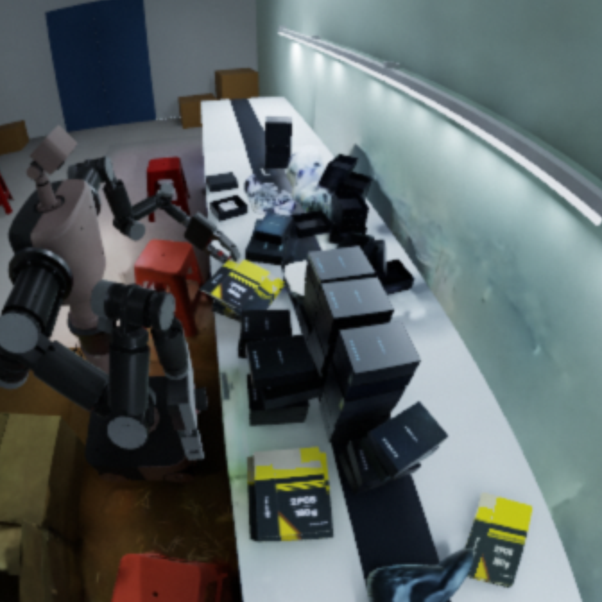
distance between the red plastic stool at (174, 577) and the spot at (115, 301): 1010 mm
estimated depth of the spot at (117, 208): 1199 mm
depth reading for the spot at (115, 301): 504 mm
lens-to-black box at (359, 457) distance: 941 mm
